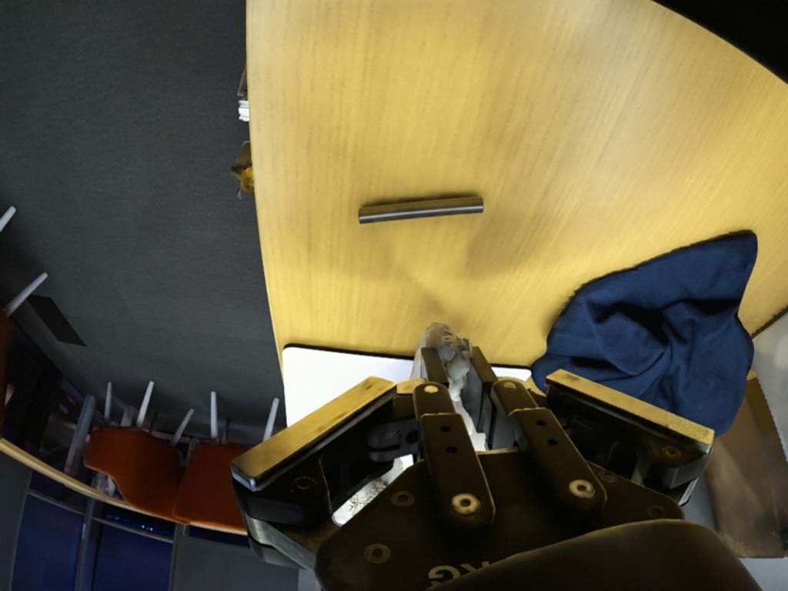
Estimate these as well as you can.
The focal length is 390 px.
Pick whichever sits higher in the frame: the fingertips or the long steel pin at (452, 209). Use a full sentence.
In the frame, the long steel pin at (452, 209) appears higher than the fingertips.
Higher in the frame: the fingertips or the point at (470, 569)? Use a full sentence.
The fingertips are higher in the frame.
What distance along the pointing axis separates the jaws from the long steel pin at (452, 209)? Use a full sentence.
Moving straight along its axis, the tool tip reaches the level of the long steel pin at (452, 209) after 0.022 m.
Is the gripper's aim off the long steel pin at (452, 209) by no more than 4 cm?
Nope
